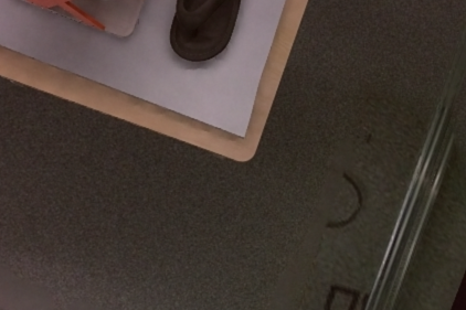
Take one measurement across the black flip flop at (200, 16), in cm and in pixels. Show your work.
Actual size ≈ 11.7 cm
Endpoints: (175, 11), (234, 24)
Apparent size = sqrt((234 - 175)^2 + (24 - 11)^2) = 60 px
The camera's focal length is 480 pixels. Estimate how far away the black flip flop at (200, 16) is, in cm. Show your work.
Distance from the camera = focal length * actual size / apparent size = 480 * 11.7 / 60 = 93.6 cm
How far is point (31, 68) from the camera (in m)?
0.919
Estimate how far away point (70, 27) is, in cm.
91.4
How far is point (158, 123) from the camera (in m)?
0.959
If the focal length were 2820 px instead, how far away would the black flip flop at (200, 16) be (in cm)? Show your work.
Distance from the camera = focal length * actual size / apparent size = 2820 * 11.7 / 60 = 549.9 cm
